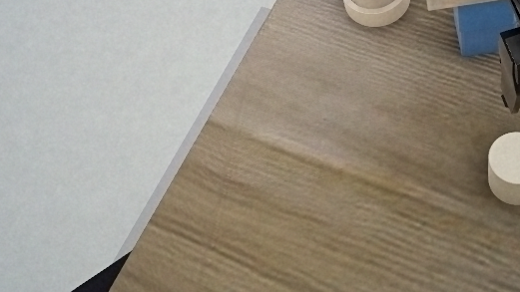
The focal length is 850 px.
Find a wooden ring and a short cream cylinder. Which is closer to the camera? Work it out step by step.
Wooden ring: pixel (370, 14), depth: about 50.1 cm
Short cream cylinder: pixel (509, 176), depth: about 41.9 cm
Compare the depths: 41.9 < 50.1
Answer: short cream cylinder
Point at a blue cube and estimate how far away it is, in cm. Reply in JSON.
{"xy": [500, 10], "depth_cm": 44.8}
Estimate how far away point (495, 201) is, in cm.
44.5
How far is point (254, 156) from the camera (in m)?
0.49
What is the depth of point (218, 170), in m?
0.49
